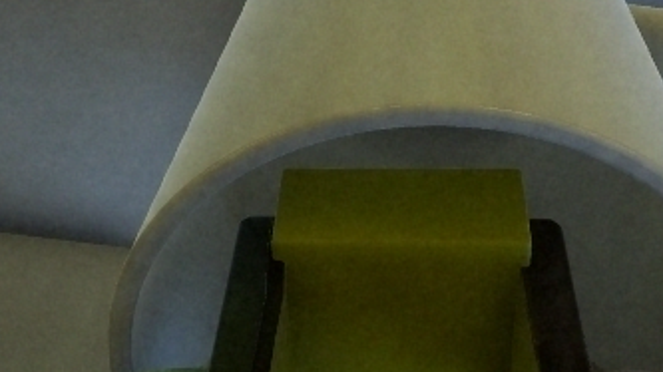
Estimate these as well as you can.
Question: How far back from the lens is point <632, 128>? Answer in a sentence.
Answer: In this image, the depth of point <632, 128> is roughly 13.3 centimeters.

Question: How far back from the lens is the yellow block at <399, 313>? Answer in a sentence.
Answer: In this image, the depth of the yellow block at <399, 313> is roughly 15.2 centimeters.

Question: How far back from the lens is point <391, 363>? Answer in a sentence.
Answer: In this image, the depth of point <391, 363> is roughly 15.7 centimeters.

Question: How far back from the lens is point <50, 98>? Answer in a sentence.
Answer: In this image, the depth of point <50, 98> is roughly 25.7 centimeters.

